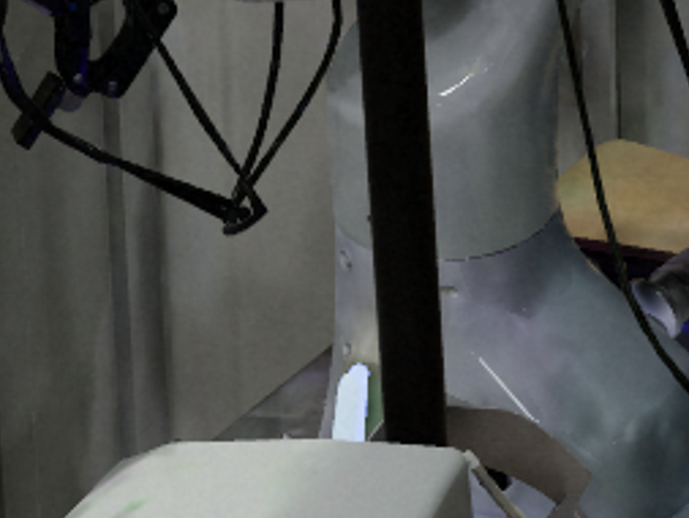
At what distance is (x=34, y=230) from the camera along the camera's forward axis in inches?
180.11

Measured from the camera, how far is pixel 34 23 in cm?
449.4

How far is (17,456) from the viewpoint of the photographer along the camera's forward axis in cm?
456.7

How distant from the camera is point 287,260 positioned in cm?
476.2

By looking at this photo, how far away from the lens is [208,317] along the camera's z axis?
4.80 m

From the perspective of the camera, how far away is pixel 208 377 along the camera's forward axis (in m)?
4.82

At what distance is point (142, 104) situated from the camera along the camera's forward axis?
15.446 feet

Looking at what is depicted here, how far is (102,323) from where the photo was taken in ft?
15.49

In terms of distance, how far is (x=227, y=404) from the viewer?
190.08 inches
